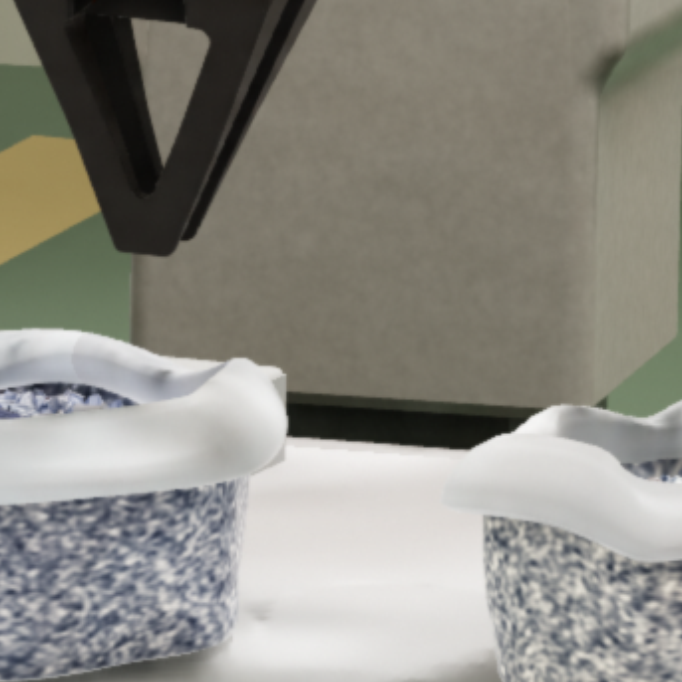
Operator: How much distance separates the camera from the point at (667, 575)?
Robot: approx. 1.36 meters
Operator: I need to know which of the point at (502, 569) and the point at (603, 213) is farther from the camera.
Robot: the point at (603, 213)
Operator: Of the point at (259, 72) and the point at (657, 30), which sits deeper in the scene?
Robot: the point at (657, 30)
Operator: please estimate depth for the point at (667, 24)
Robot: approx. 2.03 meters
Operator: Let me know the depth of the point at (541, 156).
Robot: approx. 1.97 meters
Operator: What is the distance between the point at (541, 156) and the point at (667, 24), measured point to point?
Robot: approx. 0.09 meters
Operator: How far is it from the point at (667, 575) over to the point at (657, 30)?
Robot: approx. 0.67 meters
